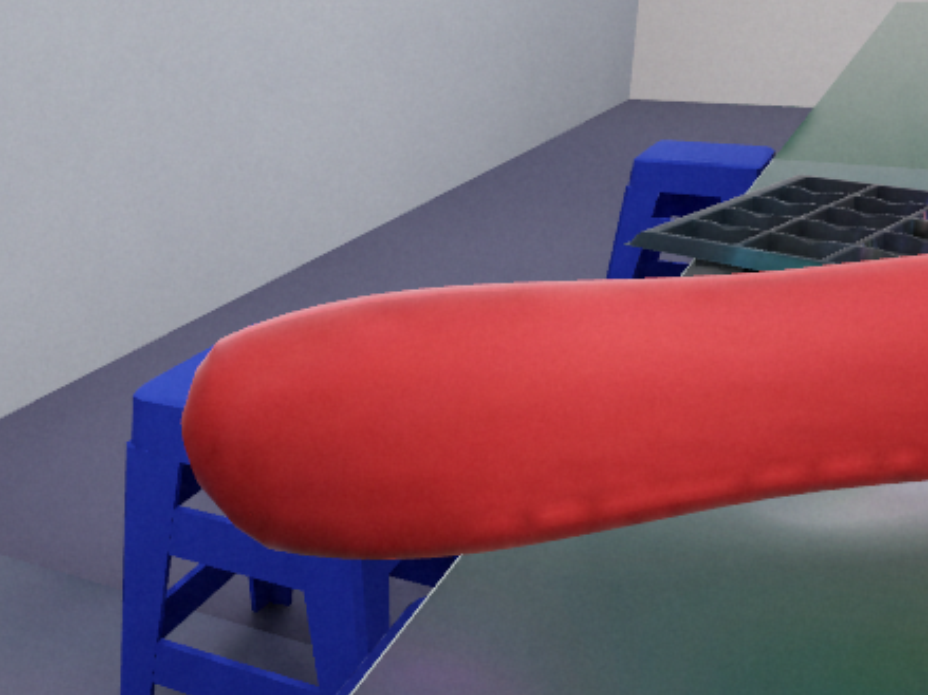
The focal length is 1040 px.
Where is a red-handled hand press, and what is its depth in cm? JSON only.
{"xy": [368, 459], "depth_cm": 6.5}
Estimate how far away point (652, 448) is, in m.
0.065
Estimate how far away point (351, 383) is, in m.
0.064
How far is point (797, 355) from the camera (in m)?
0.064
